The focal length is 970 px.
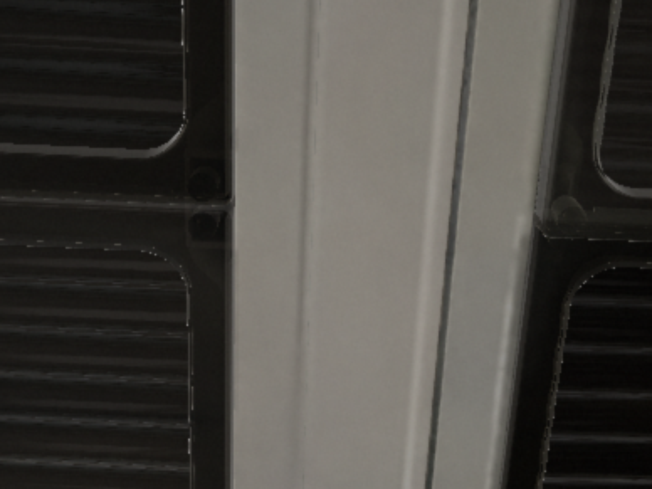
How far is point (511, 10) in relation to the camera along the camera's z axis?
18.3cm

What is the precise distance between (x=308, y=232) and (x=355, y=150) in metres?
0.020

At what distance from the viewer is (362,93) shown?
0.620 feet

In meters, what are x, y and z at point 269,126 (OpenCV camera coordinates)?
(-0.011, -0.023, 0.192)

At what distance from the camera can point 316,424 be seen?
215 millimetres

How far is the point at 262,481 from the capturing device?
22.0 cm

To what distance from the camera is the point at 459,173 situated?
0.639ft

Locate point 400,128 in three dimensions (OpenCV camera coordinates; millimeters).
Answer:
(15, -23, 191)

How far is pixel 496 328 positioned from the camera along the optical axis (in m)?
0.205

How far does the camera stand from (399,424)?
0.704 feet

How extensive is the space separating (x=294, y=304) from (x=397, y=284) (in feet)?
0.073

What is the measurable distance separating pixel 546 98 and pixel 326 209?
0.049 metres

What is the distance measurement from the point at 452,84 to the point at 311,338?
6.1 centimetres

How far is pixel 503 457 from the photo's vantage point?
0.217 metres

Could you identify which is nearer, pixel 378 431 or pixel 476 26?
pixel 476 26

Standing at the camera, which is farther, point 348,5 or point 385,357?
point 385,357

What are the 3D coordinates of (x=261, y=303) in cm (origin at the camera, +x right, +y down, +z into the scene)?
(-1.4, 1.2, 20.5)

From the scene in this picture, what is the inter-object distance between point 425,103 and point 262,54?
3.3 centimetres

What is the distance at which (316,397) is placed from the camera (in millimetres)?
212

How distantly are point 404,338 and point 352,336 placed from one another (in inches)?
0.44
